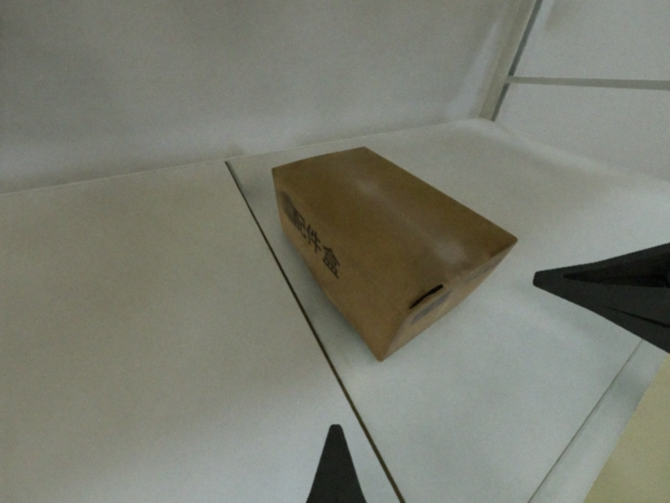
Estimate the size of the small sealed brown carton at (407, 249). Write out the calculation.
True size: about 17.3 cm
Edge pixels: (331, 152), (454, 308)
Size in the image = sqrt((454 - 331)^2 + (308 - 152)^2) = 199 px
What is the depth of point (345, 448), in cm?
8.0
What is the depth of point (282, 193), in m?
0.20
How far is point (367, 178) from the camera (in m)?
0.19
